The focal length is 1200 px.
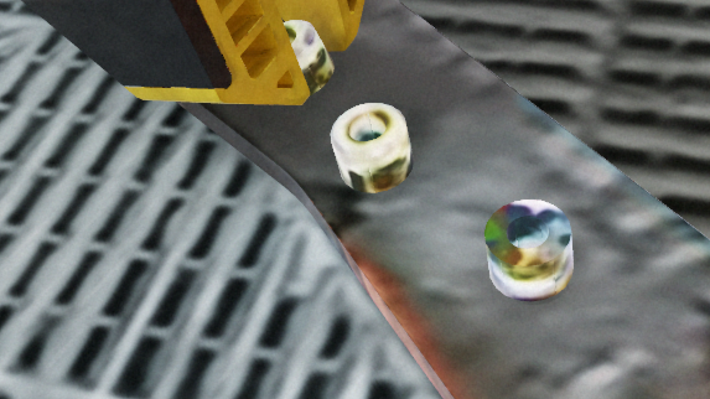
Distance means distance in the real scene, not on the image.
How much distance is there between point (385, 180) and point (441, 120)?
0.026 m

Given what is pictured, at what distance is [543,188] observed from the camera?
0.274 metres

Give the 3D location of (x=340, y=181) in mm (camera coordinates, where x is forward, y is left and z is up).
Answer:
(287, 4, 4)

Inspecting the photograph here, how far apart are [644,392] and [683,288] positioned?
0.027 metres

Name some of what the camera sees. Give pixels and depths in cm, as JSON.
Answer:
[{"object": "roller", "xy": [379, 138], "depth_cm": 27.5}]

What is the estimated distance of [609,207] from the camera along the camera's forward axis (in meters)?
0.267

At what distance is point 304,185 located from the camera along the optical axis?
0.945 feet

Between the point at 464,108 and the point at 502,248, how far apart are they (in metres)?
0.058

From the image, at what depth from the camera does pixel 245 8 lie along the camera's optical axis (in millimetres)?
270

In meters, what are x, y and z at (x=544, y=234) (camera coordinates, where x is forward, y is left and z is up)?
(0.254, -0.040, -0.007)

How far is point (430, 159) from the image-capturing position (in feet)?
0.940

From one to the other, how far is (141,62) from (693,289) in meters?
0.131

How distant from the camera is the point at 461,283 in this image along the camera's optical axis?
26.0 centimetres

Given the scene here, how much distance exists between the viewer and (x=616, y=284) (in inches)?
9.97

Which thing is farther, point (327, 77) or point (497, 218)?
point (327, 77)

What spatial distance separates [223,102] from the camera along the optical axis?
266 mm

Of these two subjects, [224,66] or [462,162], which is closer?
[224,66]

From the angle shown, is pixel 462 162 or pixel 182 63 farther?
pixel 462 162
